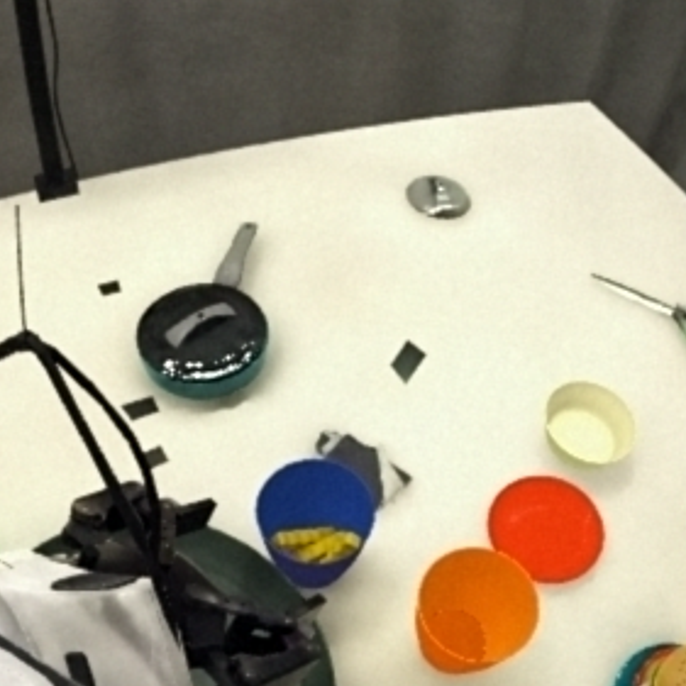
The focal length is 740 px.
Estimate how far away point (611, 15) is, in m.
1.468
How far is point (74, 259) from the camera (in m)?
0.691
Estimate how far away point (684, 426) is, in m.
0.640
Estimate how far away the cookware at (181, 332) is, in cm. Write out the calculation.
Actual size ~ 11.1 cm
Edges: (136, 332), (266, 332)
Size in the image = 266 - 136 = 130 px
Depth = focal length * actual size / size in the image = 740 * 11.1 / 130 = 63.2 cm
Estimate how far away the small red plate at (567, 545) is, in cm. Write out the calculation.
Actual size ~ 9.4 cm
Edges: (500, 489), (593, 563)
Size in the image = sqrt((593 - 500)**2 + (563 - 489)**2) = 119 px
Depth = focal length * actual size / size in the image = 740 * 9.4 / 119 = 58.5 cm
